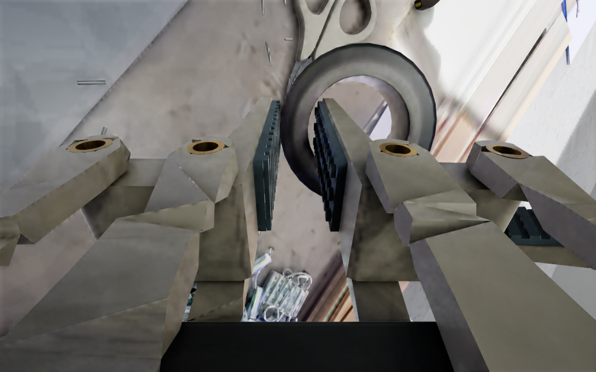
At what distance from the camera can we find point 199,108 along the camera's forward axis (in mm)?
175

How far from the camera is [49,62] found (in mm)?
131

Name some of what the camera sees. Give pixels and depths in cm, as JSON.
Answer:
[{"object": "black tape roll", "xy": [408, 82], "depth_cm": 9.2}]

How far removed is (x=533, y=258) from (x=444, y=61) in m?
0.308

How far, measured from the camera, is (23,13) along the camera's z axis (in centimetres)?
12.3

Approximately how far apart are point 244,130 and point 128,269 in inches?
1.92

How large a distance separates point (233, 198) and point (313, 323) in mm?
25

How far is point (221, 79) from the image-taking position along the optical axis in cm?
17.9

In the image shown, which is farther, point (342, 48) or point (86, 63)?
point (86, 63)

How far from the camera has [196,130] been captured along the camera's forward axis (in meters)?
0.176

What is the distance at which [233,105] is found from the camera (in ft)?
0.611

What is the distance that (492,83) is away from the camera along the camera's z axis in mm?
332

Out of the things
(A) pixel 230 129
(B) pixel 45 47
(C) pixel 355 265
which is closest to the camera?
(C) pixel 355 265

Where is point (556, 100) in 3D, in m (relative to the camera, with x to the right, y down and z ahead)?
(0.525, -0.174, 0.523)

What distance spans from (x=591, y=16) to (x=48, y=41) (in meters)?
0.872

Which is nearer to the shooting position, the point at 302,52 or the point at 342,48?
the point at 342,48

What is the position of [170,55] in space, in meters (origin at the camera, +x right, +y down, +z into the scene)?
(-0.079, -0.081, 0.161)

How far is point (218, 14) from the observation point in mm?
170
